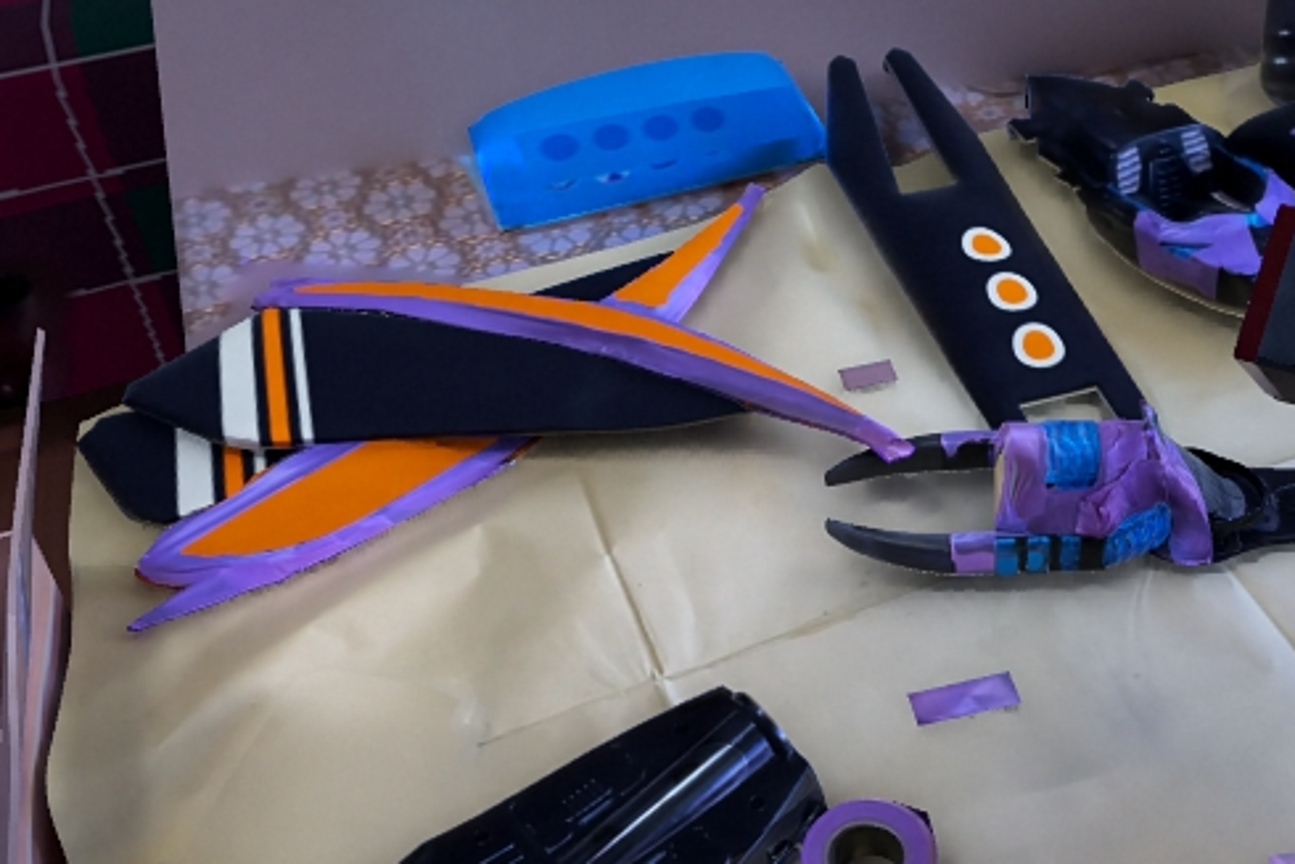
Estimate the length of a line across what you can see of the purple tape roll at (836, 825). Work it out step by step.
Real size ≈ 4.4 cm
Edge pixels: (801, 856), (938, 856)
Size in pixels = 938 − 801 = 137 px
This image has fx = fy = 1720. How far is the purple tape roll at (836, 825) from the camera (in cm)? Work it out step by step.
Depth = focal length × real size ÷ size in pixels = 1720 × 4.4 ÷ 137 = 55.2 cm
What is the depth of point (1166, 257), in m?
0.782
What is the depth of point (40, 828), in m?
0.620
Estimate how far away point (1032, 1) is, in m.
1.038
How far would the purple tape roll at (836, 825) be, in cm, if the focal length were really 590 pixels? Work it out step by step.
Depth = focal length × real size ÷ size in pixels = 590 × 4.4 ÷ 137 = 18.9 cm
